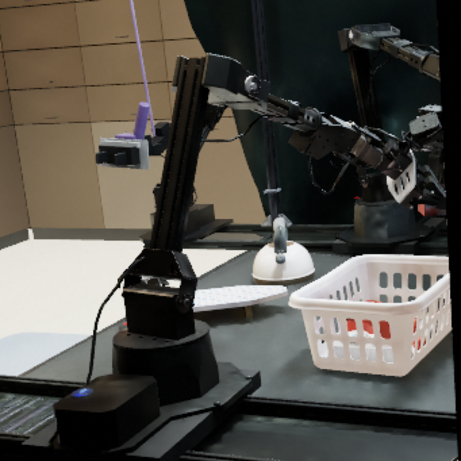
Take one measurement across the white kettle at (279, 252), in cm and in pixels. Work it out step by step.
True size: about 9.8 cm
Edge pixels: (258, 252), (308, 252)
Size in the image = 308 - 258 = 50 px
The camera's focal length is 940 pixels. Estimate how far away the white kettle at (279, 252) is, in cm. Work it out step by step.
Distance from the camera = focal length * true size / size in the image = 940 * 9.8 / 50 = 184.2 cm
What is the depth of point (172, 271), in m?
1.180
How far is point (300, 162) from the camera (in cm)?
225.3
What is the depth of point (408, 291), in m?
1.524
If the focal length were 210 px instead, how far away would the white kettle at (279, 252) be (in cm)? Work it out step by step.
Distance from the camera = focal length * true size / size in the image = 210 * 9.8 / 50 = 41.2 cm
